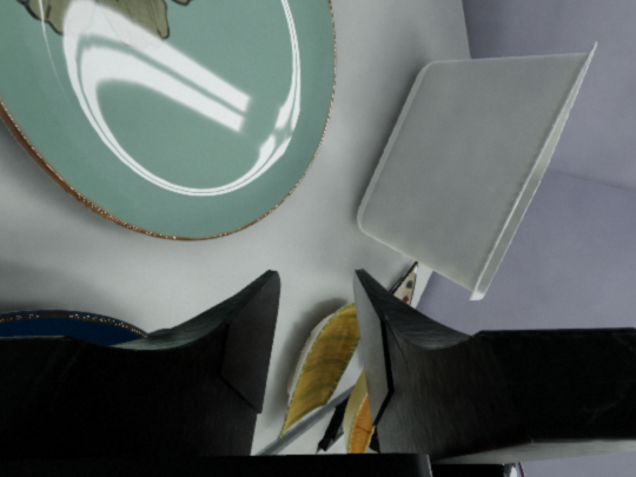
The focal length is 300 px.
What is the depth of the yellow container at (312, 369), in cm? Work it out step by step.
True size ≈ 21.3 cm
Edge pixels: (288, 428), (351, 302)
Size in pixels = √((351 − 288)² + (428 − 302)²) = 141 px
Depth = focal length × true size ÷ size in pixels = 300 × 21.3 ÷ 141 = 45.3 cm
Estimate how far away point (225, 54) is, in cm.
17.9
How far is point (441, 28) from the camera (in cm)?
38.8
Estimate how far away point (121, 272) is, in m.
0.188
